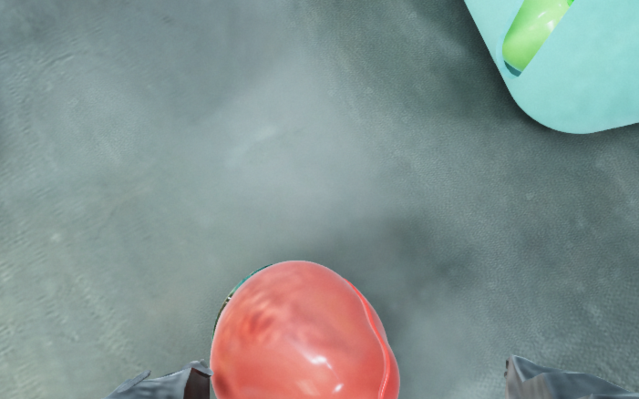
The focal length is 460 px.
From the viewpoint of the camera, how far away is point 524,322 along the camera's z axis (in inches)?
5.84

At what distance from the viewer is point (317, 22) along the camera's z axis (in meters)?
0.17

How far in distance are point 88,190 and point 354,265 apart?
0.303 feet

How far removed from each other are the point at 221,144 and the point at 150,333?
6.6 centimetres

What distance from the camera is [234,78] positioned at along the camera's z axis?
0.16 metres

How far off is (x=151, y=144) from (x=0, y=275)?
0.211ft

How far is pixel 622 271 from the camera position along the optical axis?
151 millimetres

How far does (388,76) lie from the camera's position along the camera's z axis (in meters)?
0.16

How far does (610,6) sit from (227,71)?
0.12m

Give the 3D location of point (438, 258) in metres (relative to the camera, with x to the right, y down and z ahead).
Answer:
(0.039, 0.019, 0.152)

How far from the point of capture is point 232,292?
121mm

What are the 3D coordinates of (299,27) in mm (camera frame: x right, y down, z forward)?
(-7, -62, 165)

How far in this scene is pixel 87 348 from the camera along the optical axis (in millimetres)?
146

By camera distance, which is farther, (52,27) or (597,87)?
(52,27)

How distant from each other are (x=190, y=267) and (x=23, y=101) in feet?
0.27

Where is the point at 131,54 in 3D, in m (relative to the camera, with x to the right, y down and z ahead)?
(-0.067, -0.052, 0.163)

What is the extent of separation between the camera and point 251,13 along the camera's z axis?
16.6 centimetres

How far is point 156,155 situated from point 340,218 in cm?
6.6

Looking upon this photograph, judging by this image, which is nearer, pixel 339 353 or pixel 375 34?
pixel 339 353

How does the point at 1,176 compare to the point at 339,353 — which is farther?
the point at 1,176

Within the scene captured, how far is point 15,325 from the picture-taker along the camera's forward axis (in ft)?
0.48
